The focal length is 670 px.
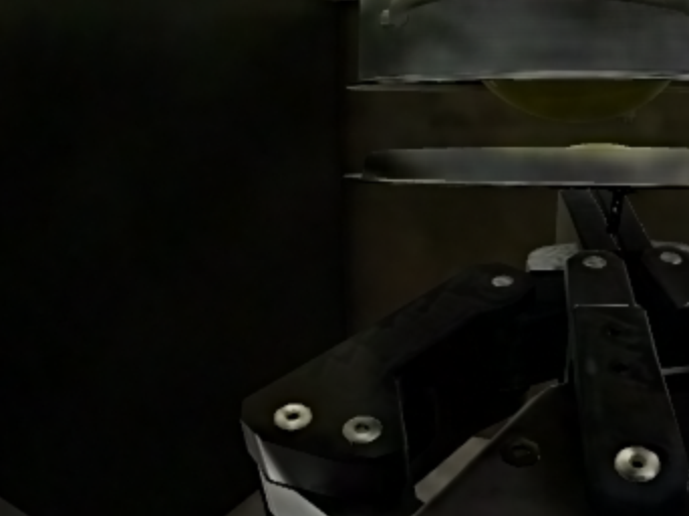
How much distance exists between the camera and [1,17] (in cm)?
19.1

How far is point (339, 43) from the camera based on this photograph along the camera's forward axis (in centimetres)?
37.1

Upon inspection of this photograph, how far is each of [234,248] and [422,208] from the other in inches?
4.37

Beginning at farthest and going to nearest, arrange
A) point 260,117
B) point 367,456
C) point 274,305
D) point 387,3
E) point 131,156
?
1. point 274,305
2. point 260,117
3. point 131,156
4. point 387,3
5. point 367,456

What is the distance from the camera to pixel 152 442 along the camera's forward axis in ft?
0.89

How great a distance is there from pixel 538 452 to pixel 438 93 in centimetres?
29.0

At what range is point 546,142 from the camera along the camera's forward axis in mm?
322

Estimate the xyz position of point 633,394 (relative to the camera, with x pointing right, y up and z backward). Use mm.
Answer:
(36, -18, -78)

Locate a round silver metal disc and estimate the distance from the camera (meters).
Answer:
(609, 160), 0.096 meters

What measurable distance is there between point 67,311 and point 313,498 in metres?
0.17

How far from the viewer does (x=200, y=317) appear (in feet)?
0.97

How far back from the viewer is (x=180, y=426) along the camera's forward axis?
28.8cm

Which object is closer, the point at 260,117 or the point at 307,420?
the point at 307,420

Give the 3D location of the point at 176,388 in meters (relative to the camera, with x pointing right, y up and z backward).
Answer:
(-0.074, -0.057, -0.285)

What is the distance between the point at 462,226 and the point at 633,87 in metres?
0.23

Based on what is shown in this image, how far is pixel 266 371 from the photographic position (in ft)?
1.12

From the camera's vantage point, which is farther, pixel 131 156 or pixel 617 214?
pixel 131 156

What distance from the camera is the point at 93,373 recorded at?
24.4 cm
